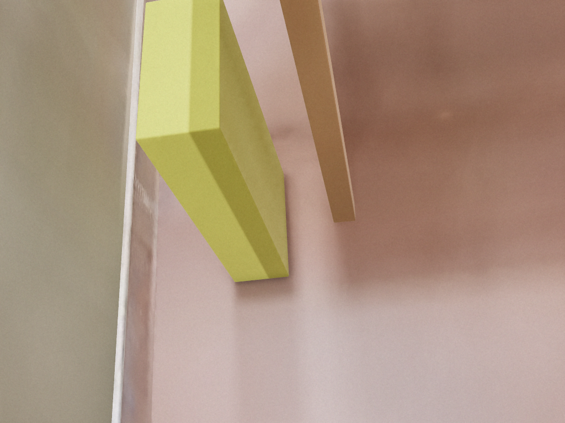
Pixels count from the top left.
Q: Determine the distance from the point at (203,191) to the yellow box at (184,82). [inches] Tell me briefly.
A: Roughly 5.2 inches.
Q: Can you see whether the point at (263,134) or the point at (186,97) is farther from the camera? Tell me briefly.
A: The point at (263,134) is the more distant one.
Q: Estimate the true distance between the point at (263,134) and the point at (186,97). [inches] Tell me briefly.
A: Roughly 9.9 inches in a straight line.
